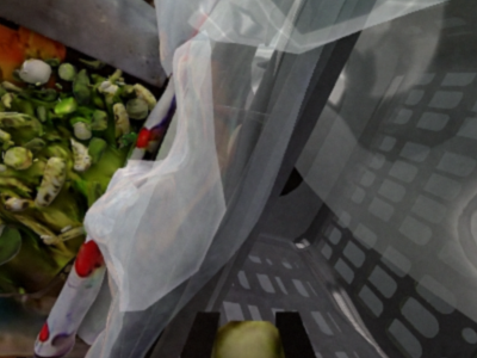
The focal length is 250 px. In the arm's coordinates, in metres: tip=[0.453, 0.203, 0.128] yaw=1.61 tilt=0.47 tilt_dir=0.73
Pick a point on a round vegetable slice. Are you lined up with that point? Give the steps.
Round vegetable slice: pixel (31, 72)
Going straight down, the gripper lands at: (225, 272)
Error right in the picture ≈ -0.146 m
Error up in the picture ≈ 0.081 m
Picture right, in the arm's axes = (cos(yaw), sin(yaw)) = (cos(1.61), sin(1.61)) = (-0.039, 0.999)
Picture up, in the arm's axes = (-sin(yaw), cos(yaw)) = (-0.999, -0.039)
Move = error right * picture right + error up * picture up = -0.146 * (-0.039, 0.999) + 0.081 * (-0.999, -0.039) = (-0.075, -0.149) m
New position = tip + move = (0.453, 0.203) + (-0.075, -0.149) = (0.378, 0.054) m
Length of the move = sqrt((-0.075)^2 + (-0.149)^2) = 0.167 m
Lined up (within 0.02 m)? 0.167 >= 0.02, so no
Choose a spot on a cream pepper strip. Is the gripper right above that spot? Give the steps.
Cream pepper strip: pixel (119, 129)
Going straight down, the gripper lands at: (225, 272)
Error right in the picture ≈ -0.072 m
Error up in the picture ≈ 0.016 m
Picture right, in the arm's axes = (cos(yaw), sin(yaw)) = (cos(1.61), sin(1.61)) = (-0.039, 0.999)
Picture up, in the arm's axes = (-sin(yaw), cos(yaw)) = (-0.999, -0.039)
Move = error right * picture right + error up * picture up = -0.072 * (-0.039, 0.999) + 0.016 * (-0.999, -0.039) = (-0.013, -0.073) m
New position = tip + move = (0.453, 0.203) + (-0.013, -0.073) = (0.440, 0.130) m
Length of the move = sqrt((-0.013)^2 + (-0.073)^2) = 0.074 m
Lined up (within 0.02 m)? 0.074 >= 0.02, so no
